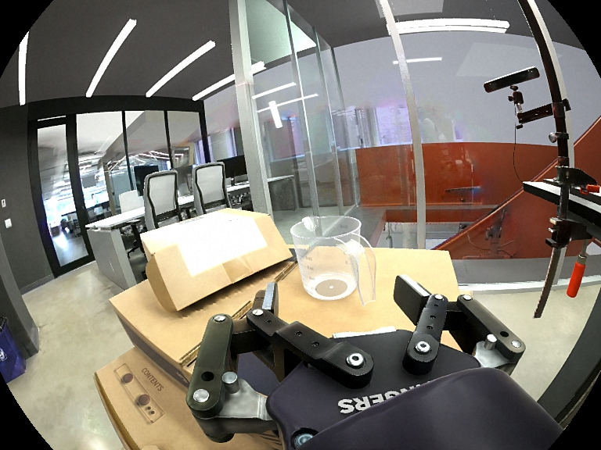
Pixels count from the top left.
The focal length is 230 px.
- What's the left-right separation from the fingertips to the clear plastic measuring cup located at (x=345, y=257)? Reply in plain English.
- Compared with the fingertips, the clear plastic measuring cup located at (x=345, y=257) sits off to the side by 0.024 metres right.
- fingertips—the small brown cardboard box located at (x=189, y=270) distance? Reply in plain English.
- From the end effector fingertips to the small brown cardboard box located at (x=189, y=270) it is 0.198 metres.
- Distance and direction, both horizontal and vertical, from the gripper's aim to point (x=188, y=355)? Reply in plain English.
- In the wrist camera view, aligning the jaws with point (x=188, y=355) takes a move of 0.139 metres left and 0.089 metres down.
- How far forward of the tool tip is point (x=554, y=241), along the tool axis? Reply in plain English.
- Point (x=554, y=241) lies ahead of the gripper tips, along the gripper axis, by 0.011 metres.
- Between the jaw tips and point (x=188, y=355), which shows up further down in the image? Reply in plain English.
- Point (x=188, y=355) is further down in the image.
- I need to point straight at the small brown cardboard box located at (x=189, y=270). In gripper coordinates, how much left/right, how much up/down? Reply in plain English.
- To center the small brown cardboard box located at (x=189, y=270) on the tool axis, the gripper moves 0.164 metres left and 0.033 metres down.
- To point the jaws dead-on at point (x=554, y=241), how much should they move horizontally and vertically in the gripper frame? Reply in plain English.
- The gripper is lined up with point (x=554, y=241) once it moves 0.355 metres right and 0.015 metres up.
